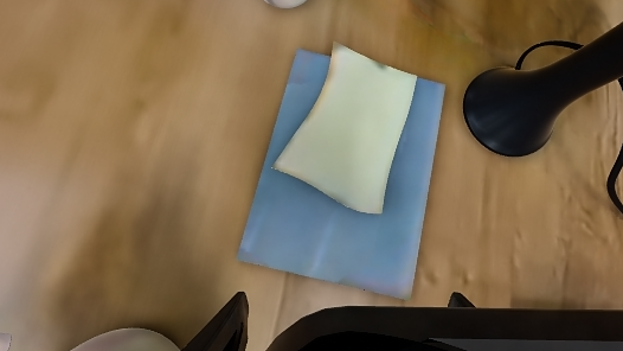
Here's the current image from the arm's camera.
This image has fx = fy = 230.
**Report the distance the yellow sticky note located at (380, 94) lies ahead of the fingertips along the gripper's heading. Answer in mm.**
172mm.

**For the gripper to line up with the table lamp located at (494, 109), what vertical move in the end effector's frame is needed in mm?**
55mm up.

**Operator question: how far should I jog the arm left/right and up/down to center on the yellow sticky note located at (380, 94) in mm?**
38mm to the right, 68mm up.

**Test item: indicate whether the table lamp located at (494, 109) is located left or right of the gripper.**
Right.

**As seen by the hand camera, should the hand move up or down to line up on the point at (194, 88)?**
Up.

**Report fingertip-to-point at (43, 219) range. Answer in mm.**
303mm.

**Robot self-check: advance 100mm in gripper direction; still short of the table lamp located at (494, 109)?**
Yes.

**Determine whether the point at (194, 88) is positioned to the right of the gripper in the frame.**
No.

